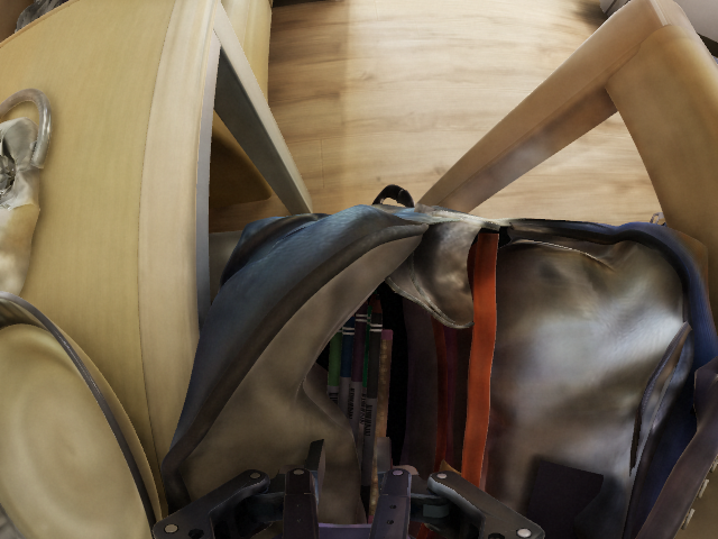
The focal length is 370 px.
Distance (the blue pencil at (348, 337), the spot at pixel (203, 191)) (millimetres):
158
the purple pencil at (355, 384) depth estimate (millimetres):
222
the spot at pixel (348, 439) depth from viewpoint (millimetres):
203
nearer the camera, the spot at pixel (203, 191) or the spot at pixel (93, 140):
spot at pixel (93, 140)
